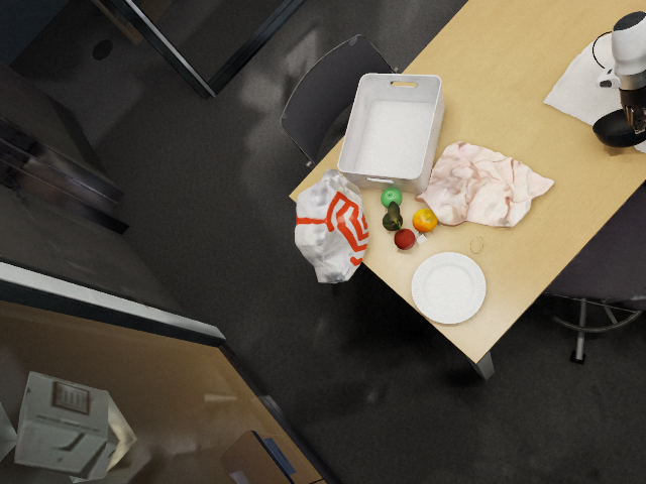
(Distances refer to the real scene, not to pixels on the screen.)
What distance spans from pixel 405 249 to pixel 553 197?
0.50 m

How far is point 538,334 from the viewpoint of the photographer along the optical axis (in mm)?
2447

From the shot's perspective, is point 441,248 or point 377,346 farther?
point 377,346

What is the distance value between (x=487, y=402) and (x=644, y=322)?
2.629 feet

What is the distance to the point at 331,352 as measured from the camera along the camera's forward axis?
9.007 ft

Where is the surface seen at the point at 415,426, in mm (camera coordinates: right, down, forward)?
(454, 905, 2498)

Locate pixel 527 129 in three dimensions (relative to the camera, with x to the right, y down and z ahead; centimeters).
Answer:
(69.5, -38.3, 172.8)

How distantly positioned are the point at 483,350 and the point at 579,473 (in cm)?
114.0

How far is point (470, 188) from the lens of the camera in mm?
1689

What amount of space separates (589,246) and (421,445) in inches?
50.29

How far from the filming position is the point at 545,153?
1.68 m

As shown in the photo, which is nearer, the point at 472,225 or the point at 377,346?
the point at 472,225

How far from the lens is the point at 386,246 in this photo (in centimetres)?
176.5

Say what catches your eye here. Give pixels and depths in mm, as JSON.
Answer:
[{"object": "pink cloth", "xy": [477, 193], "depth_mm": 1694}, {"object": "yellow-orange fruit", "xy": [423, 217], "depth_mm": 1688}, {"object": "white plate", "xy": [454, 281], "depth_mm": 1651}, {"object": "chair", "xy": [336, 89], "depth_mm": 1981}, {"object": "white plastic bin", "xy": [386, 126], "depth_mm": 1905}]

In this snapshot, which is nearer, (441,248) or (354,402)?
(441,248)

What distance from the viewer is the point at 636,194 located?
5.787 feet

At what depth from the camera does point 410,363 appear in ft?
8.52

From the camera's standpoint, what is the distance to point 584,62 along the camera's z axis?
1731 millimetres
